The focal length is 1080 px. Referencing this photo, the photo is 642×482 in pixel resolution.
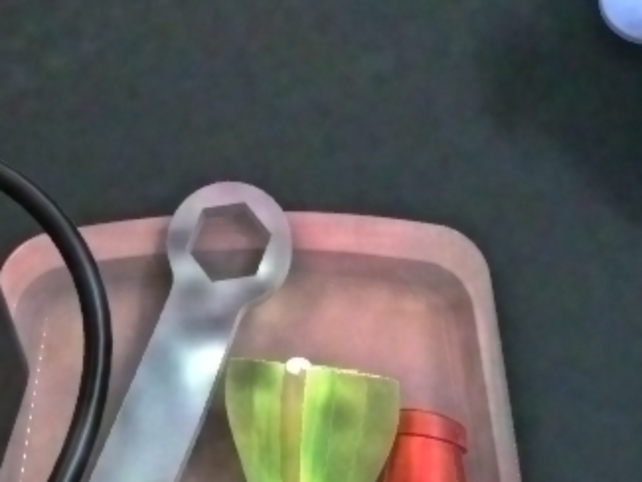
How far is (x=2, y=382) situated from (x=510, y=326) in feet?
0.644

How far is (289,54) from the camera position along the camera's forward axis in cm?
37.4

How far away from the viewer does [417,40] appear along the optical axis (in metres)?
0.375

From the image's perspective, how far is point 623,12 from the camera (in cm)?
31.7

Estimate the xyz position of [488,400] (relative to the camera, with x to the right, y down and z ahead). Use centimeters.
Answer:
(4.5, 4.3, 31.4)

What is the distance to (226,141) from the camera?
0.361m

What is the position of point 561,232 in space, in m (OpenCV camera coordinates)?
(0.073, -0.003, 0.347)

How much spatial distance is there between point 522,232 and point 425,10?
0.287 feet

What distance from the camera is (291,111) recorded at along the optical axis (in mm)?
365

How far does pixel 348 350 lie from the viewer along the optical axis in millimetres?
330

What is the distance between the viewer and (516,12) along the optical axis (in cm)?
37.9

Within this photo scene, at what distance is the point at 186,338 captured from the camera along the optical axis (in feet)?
1.018
